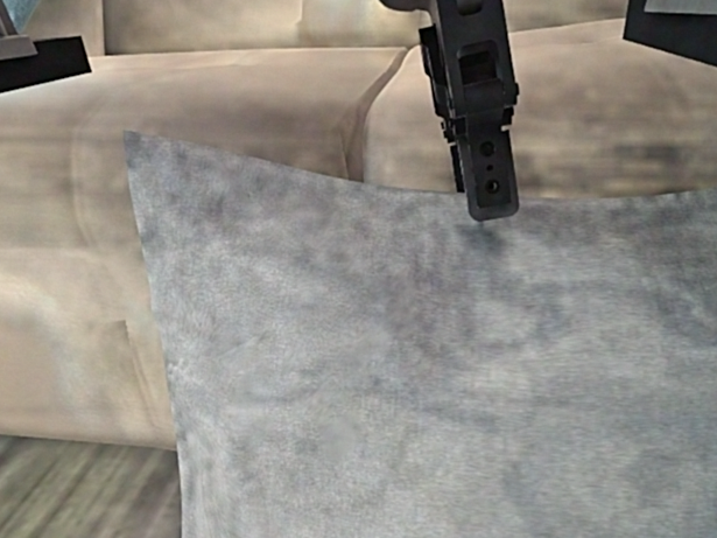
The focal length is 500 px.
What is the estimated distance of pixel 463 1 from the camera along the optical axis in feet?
0.63

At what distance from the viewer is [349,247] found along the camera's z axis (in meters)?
0.23

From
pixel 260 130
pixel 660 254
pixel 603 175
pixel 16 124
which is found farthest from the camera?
pixel 16 124

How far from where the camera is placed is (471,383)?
0.21 meters

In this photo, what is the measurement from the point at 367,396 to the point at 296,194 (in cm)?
11.5

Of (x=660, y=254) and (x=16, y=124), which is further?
(x=16, y=124)

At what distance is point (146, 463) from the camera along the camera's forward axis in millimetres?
576

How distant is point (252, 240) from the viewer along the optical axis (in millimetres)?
235

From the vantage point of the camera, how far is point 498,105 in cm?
19.4

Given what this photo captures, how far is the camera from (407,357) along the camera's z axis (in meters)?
0.21

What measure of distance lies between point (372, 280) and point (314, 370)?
0.153 ft

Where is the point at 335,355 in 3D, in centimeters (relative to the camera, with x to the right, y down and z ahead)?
(-1.0, 3.6, 21.1)

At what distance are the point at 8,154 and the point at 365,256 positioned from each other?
0.35 meters

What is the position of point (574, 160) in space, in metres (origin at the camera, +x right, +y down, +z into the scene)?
(0.142, -0.071, 0.330)

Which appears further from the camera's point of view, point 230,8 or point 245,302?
point 230,8

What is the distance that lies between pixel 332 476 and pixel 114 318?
1.048ft

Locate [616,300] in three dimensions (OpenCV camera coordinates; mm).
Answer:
(112, 14, 219)

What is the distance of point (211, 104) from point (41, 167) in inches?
5.65

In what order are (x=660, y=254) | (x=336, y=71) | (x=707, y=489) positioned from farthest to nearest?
(x=336, y=71)
(x=660, y=254)
(x=707, y=489)

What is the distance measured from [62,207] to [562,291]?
37.2 centimetres

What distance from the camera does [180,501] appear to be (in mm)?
529

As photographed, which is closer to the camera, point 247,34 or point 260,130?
point 260,130

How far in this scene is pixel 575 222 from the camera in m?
0.25
